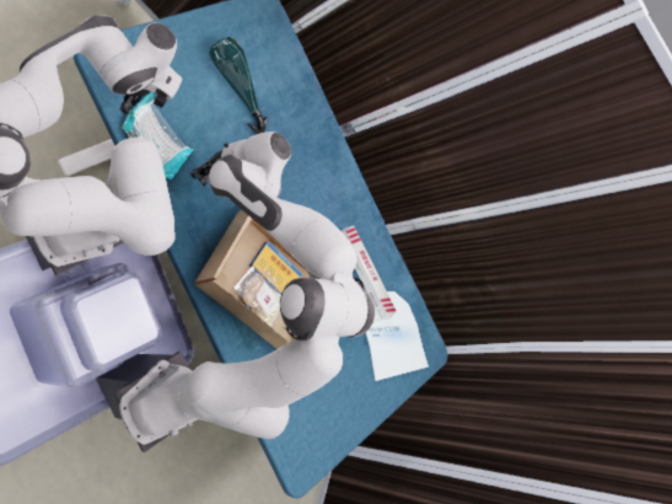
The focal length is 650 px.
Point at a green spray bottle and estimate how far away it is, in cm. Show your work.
Location: (231, 60)
Edges: (218, 40), (266, 124)
Size in the image = sqrt((266 - 218)**2 + (124 - 40)**2) = 97 px
Real size ~ 29.4 cm
Distance from the camera = focal length * real size / size in the image = 650 * 29.4 / 97 = 197.0 cm
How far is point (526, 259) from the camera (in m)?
2.11
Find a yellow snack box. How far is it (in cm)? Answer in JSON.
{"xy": [270, 261], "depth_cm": 194.5}
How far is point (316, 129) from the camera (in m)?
2.17
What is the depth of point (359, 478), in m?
2.58
